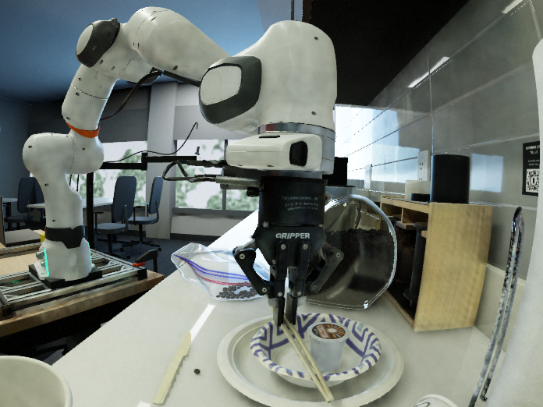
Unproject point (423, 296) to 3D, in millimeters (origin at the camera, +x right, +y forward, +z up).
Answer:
(227, 394, -138)

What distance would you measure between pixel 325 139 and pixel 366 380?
0.892ft

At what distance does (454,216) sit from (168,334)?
447mm

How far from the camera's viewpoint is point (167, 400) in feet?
0.80

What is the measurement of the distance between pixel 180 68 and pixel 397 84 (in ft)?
2.42

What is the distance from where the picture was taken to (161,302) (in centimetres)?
49.0

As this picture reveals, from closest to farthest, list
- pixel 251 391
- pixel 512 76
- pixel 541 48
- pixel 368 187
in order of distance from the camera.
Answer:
pixel 541 48, pixel 251 391, pixel 512 76, pixel 368 187

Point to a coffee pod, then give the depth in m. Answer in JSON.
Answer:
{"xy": [327, 338], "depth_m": 0.301}

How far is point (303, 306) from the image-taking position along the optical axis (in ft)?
1.68

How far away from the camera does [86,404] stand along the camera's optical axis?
209 millimetres

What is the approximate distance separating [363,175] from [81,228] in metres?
1.21

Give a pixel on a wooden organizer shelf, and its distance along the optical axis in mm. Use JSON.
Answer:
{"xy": [465, 267], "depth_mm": 386}

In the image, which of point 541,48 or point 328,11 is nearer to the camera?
point 541,48

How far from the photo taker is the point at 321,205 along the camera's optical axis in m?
0.32

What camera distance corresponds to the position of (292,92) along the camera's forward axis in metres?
0.29

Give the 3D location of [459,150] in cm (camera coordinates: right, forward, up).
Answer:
(38.3, 52.5, 11.1)

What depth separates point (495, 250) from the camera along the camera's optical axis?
390mm

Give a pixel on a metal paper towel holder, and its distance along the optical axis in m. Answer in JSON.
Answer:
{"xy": [516, 224], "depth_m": 0.162}

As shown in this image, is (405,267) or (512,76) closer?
(512,76)

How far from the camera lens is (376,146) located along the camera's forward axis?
118.1 centimetres
